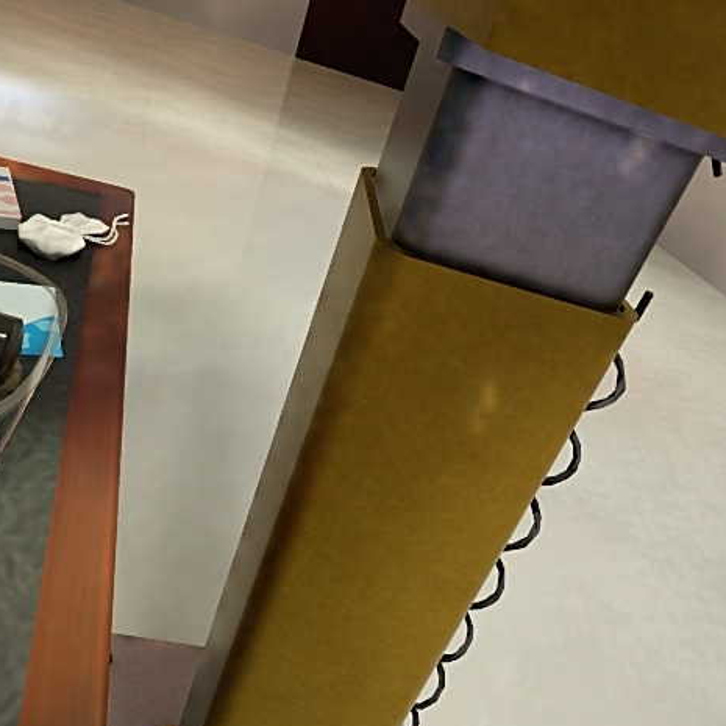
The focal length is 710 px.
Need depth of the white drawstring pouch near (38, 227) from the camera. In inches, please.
26.6 inches
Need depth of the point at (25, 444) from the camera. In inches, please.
18.4 inches
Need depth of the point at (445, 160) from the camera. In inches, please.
13.9 inches
